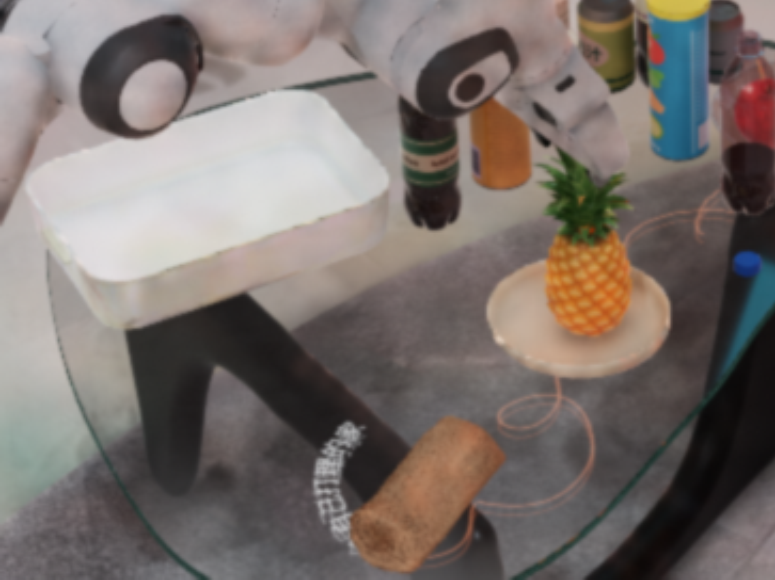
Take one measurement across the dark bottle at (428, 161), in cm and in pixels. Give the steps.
Actual size ≈ 6.3 cm
Edges: (401, 163), (458, 159)
Size in pixels = √((458 - 401)² + (163 - 159)²) = 57 px
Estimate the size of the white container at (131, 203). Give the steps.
Actual size ≈ 37.1 cm
Edges: (53, 257), (371, 152)
Size in pixels = √((371 - 53)² + (257 - 152)²) = 335 px
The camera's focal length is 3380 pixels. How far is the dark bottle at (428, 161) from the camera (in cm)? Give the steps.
Distance = focal length × actual size / size in pixels = 3380 × 6.3 / 57 = 373.6 cm
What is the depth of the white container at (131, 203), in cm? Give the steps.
Distance = focal length × actual size / size in pixels = 3380 × 37.1 / 335 = 374.3 cm
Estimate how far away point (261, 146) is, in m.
3.844
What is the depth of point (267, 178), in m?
3.806
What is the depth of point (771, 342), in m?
3.869
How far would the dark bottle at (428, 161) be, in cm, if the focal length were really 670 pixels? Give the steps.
Distance = focal length × actual size / size in pixels = 670 × 6.3 / 57 = 74.1 cm
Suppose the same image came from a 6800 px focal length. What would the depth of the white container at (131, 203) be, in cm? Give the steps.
Distance = focal length × actual size / size in pixels = 6800 × 37.1 / 335 = 753.1 cm
